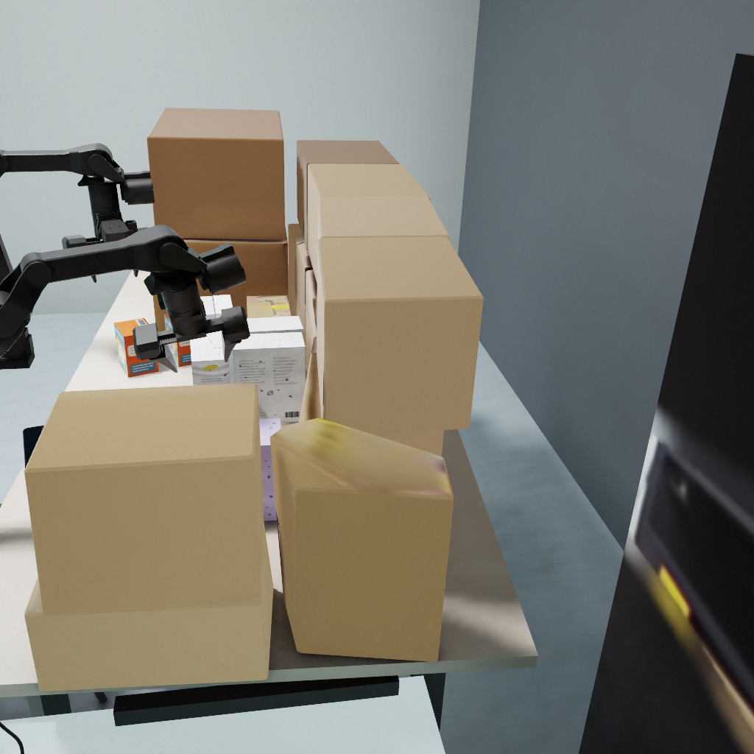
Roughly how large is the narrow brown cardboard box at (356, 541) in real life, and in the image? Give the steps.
Actual size ≈ 29.2 cm
Opposite edges: (349, 656), (364, 432)
Size in pixels = √((364 - 349)² + (656 - 432)²) = 225 px
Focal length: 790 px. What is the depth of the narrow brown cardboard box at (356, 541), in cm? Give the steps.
Distance = focal length × actual size / size in pixels = 790 × 29.2 / 225 = 102.5 cm
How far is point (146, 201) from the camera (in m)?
1.668
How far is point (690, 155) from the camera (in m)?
1.981
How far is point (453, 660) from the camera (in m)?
1.040
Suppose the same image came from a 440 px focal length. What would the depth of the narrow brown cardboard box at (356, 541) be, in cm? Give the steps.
Distance = focal length × actual size / size in pixels = 440 × 29.2 / 225 = 57.1 cm
